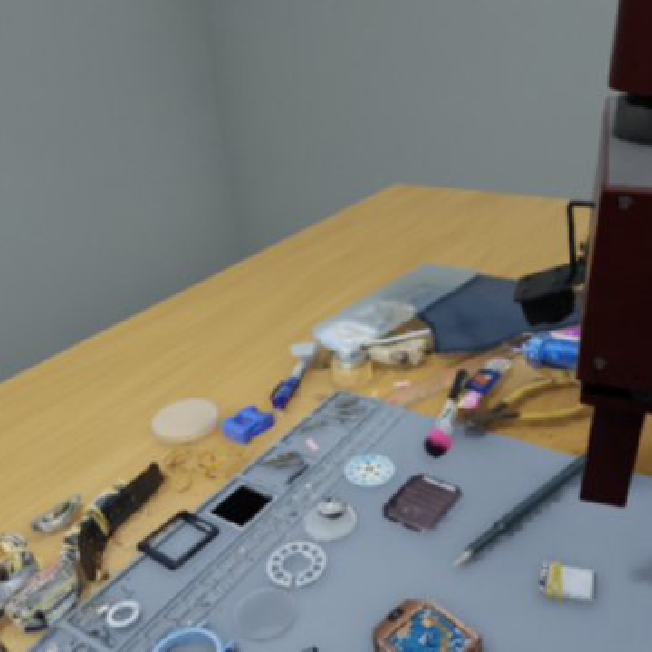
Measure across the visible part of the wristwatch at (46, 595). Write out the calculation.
Physical size ≈ 2.9 cm
Edge pixels: (31, 577), (63, 615)
Size in pixels = √((63 − 31)² + (615 − 577)²) = 50 px
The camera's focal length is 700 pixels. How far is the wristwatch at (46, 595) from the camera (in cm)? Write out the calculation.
Depth = focal length × physical size / size in pixels = 700 × 2.9 / 50 = 40.6 cm
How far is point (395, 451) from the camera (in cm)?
53.2
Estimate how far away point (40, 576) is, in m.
0.410
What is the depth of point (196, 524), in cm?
46.7
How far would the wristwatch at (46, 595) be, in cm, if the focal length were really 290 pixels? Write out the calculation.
Depth = focal length × physical size / size in pixels = 290 × 2.9 / 50 = 16.8 cm
